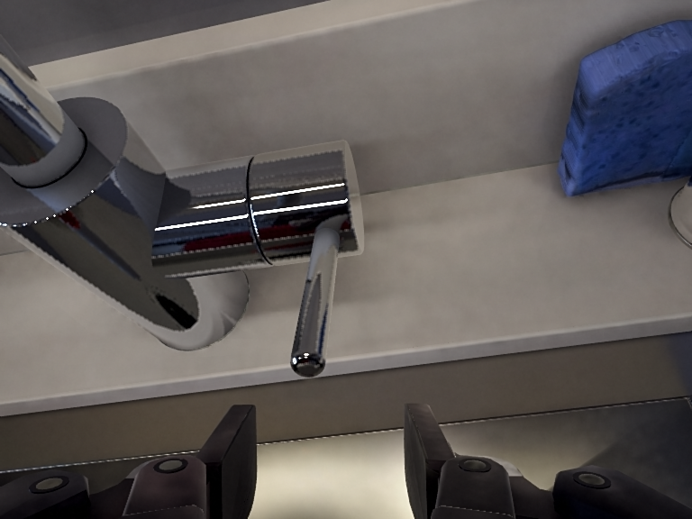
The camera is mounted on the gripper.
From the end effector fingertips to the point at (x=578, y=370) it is 0.19 m.
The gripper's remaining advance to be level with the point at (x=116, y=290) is 0.05 m.
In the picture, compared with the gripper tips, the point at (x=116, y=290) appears higher.
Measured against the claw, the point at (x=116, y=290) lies left.
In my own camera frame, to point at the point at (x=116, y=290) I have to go up.
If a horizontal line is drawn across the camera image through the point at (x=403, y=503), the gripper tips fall above it.
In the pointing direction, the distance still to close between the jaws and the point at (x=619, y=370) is 0.14 m.
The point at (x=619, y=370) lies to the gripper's right.
